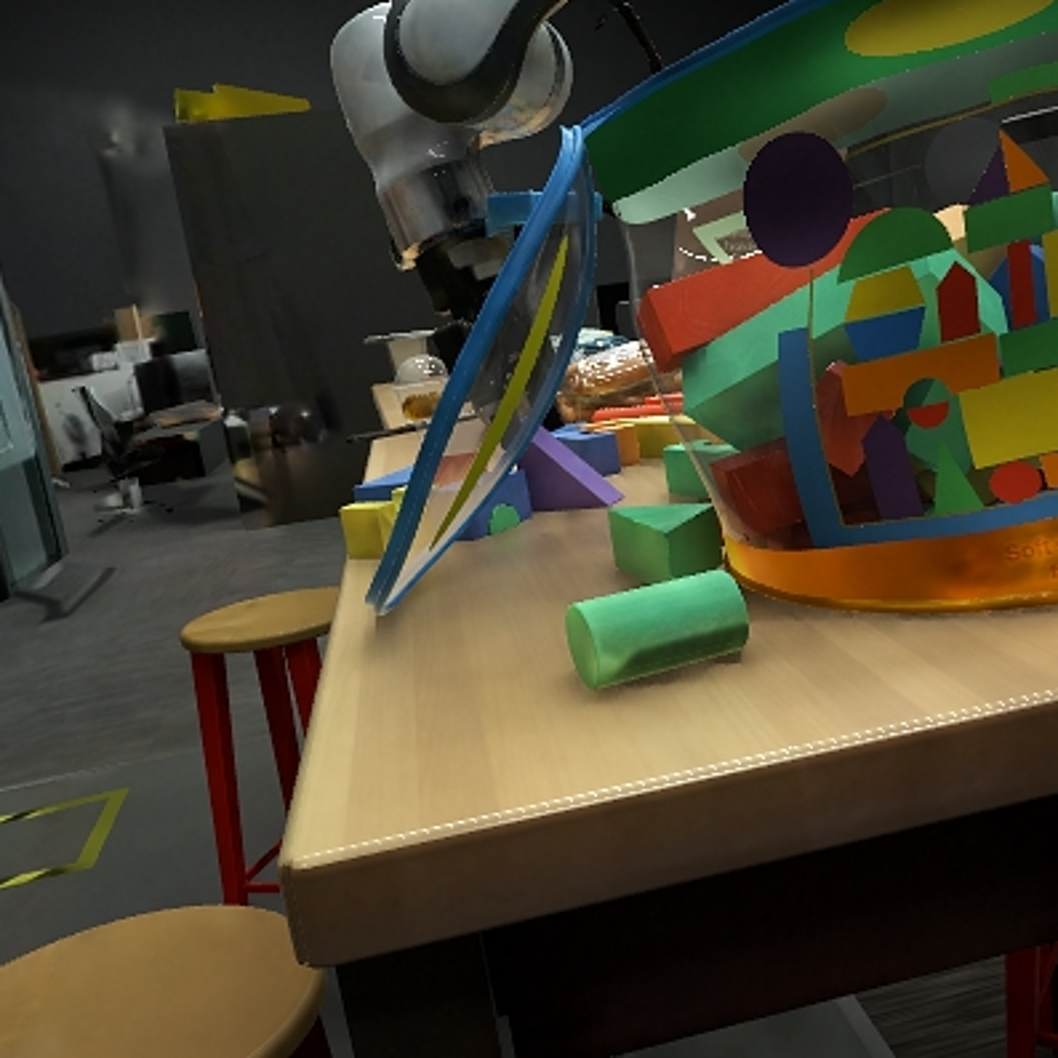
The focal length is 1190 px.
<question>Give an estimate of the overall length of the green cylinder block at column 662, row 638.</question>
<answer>roughly 0.08 m</answer>
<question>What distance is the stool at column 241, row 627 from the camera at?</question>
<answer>roughly 2.08 m</answer>
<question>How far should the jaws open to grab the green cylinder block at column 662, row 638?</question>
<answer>roughly 0.04 m</answer>
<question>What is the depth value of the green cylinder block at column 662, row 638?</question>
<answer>roughly 0.51 m</answer>
